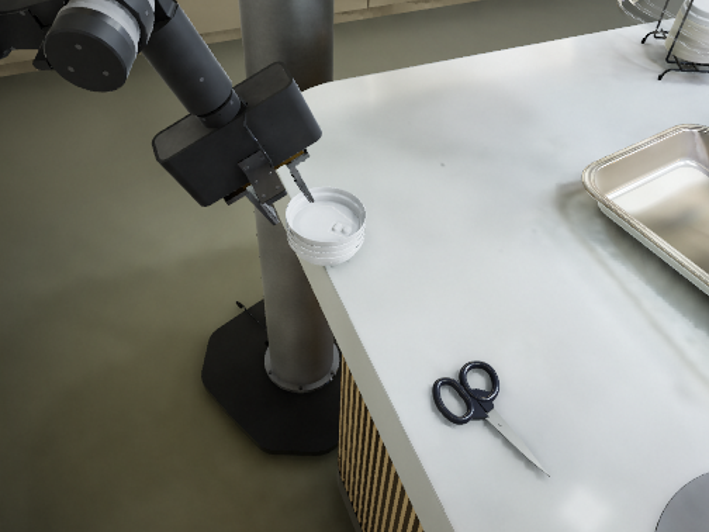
viewer distance to the point at (657, 327) (centimetres) ... 72
the black scissors seen at (477, 399) range from camera (centimetres) ... 64
the point at (242, 434) or the white cup lid seen at (327, 221) farther away ... point at (242, 434)
